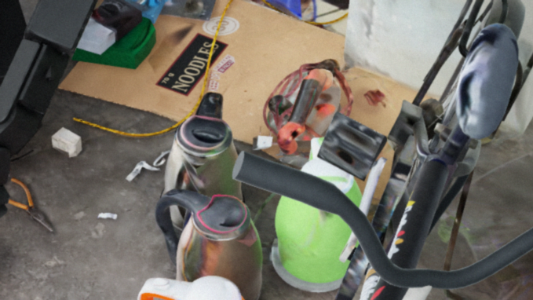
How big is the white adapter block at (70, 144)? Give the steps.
True size ~ 6.2 cm
Opposite edges: (53, 134), (81, 150)
Size in the image = sqrt((81 - 53)**2 + (150 - 134)**2) = 32 px
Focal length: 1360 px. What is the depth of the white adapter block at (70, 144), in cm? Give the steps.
Depth = focal length * true size / size in the image = 1360 * 6.2 / 32 = 263.5 cm
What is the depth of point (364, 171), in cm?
222.7
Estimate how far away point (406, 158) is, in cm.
227.5
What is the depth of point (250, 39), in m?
2.932
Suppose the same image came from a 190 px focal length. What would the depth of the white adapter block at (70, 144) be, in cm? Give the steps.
Depth = focal length * true size / size in the image = 190 * 6.2 / 32 = 36.8 cm
